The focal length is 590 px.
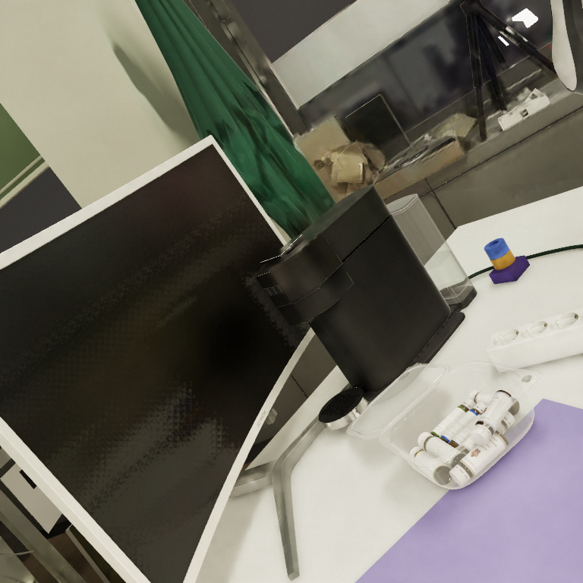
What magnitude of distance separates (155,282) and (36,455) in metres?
0.353

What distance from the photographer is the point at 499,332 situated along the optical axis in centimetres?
88.0

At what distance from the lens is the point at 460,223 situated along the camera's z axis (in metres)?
2.088

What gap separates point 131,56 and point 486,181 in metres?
1.320

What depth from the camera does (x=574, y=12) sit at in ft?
2.097

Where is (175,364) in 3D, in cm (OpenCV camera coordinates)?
(-16.5, 10.4, 84.6)

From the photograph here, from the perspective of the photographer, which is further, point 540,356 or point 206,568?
point 206,568

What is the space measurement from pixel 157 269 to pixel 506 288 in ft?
2.061

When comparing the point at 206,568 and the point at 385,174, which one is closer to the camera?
the point at 206,568

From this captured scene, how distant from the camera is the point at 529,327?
85.0 cm

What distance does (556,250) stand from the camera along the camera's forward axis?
3.574 feet

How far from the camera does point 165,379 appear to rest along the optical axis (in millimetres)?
815

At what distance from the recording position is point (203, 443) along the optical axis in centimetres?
81.7

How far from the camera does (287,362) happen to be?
1.072m

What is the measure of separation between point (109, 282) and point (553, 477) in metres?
0.597

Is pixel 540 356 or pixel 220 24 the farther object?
pixel 220 24

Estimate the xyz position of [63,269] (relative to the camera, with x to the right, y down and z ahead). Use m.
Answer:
(-0.289, -0.027, 0.753)
